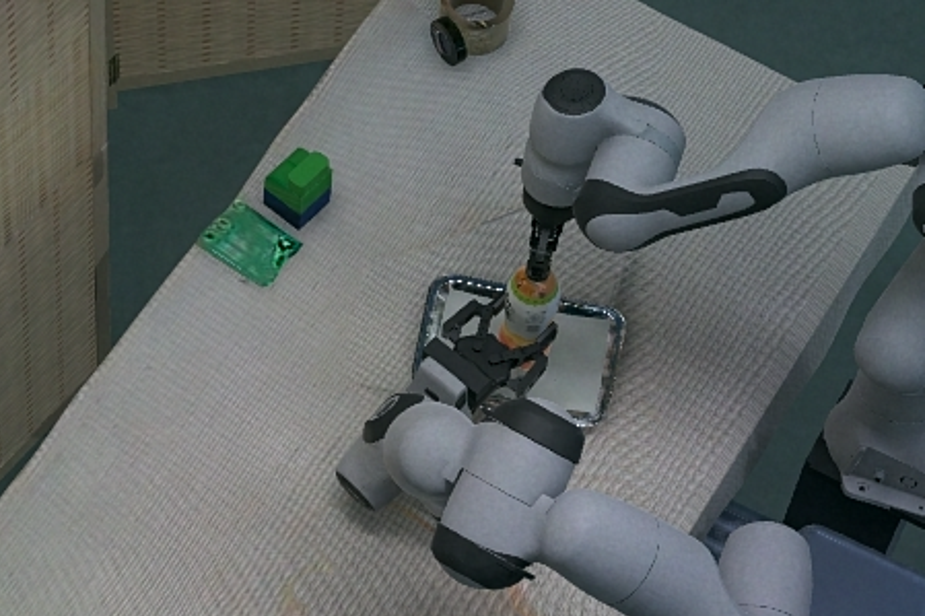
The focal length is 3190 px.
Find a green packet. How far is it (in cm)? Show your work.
Pixel: (244, 231)
Edges: (214, 219), (282, 266)
Size in pixels = √((282 − 214)² + (266 − 219)²) = 83 px
Physical size ≈ 11.3 cm
Depth = focal length × physical size / size in pixels = 3190 × 11.3 / 83 = 434.3 cm
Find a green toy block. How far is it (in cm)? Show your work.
Pixel: (295, 172)
Edges: (278, 199), (325, 156)
Size in pixels = √((325 − 278)² + (199 − 156)²) = 64 px
Physical size ≈ 8.5 cm
Depth = focal length × physical size / size in pixels = 3190 × 8.5 / 64 = 423.7 cm
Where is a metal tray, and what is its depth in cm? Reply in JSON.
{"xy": [608, 312], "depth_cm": 414.0}
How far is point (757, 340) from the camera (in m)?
4.151
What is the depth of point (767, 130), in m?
3.511
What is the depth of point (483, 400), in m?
3.977
